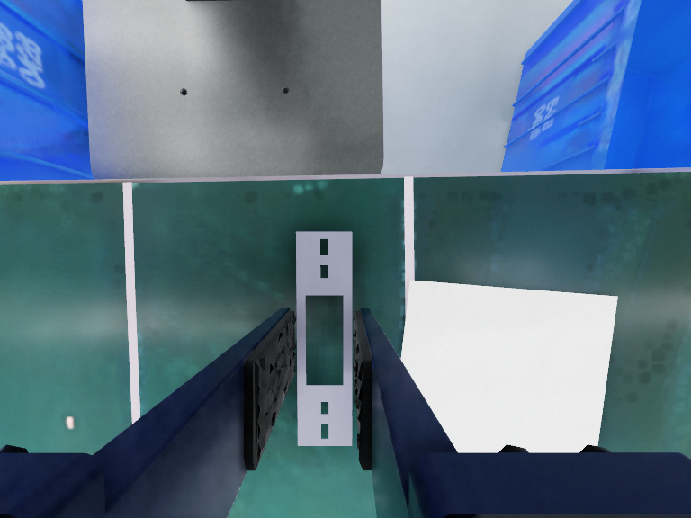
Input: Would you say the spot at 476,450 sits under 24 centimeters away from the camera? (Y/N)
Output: Y
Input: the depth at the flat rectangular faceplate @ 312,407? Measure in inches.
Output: 4.4 inches
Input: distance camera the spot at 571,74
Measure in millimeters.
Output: 623 millimeters
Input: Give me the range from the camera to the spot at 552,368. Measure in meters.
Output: 0.131 meters
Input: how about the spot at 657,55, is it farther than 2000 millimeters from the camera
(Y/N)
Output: N
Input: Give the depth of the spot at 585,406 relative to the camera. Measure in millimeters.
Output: 131 millimeters
